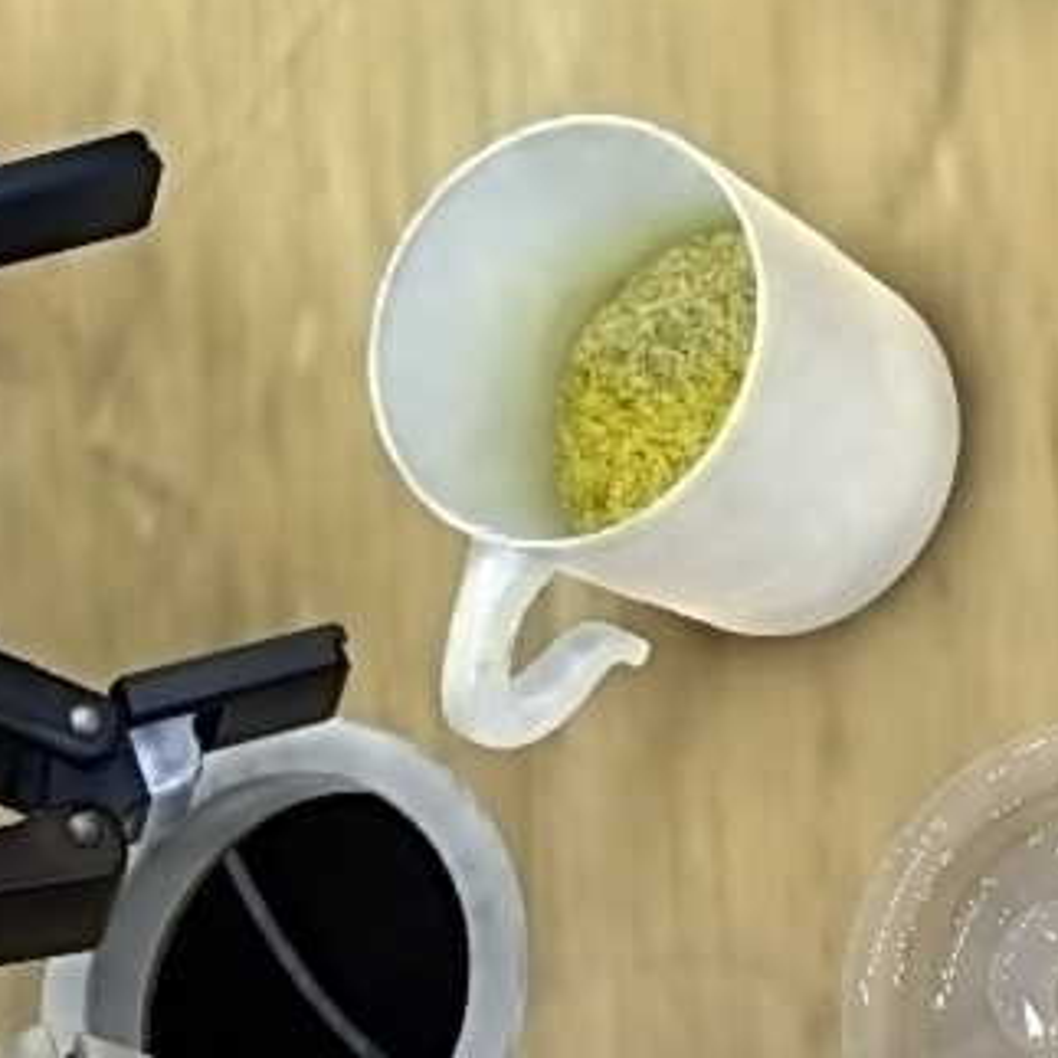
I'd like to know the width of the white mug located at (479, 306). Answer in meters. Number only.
0.09
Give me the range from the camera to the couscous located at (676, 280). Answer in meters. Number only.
1.38
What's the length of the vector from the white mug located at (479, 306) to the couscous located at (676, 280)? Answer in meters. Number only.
0.04
